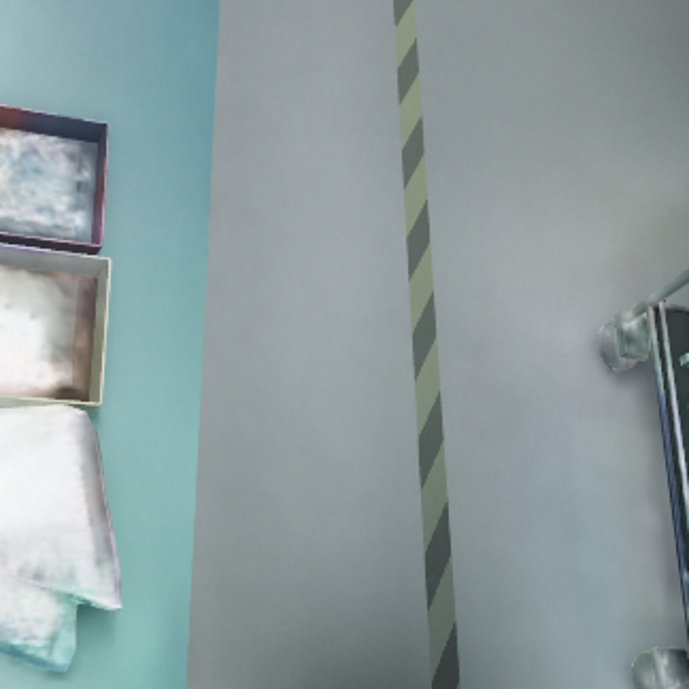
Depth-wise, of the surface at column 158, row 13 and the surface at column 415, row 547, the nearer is the surface at column 158, row 13.
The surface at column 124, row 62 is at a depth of 1.22 meters.
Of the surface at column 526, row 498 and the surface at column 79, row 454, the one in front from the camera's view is the surface at column 79, row 454.
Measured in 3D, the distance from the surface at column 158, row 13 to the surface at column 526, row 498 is 1.13 meters.
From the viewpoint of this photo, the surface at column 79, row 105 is 1.18 meters away.
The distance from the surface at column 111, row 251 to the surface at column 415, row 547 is 0.96 meters.
